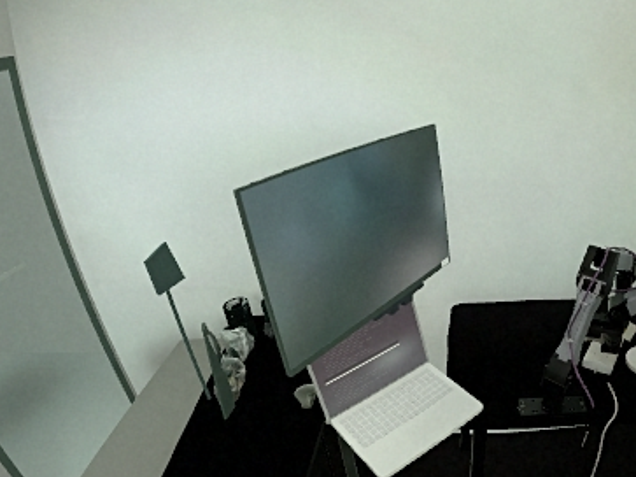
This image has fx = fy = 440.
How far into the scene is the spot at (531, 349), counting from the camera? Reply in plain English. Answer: Close to 1.311 meters.
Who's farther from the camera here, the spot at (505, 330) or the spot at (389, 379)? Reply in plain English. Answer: The spot at (505, 330), by depth.
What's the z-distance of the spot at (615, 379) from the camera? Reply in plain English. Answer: That's 1.072 meters.
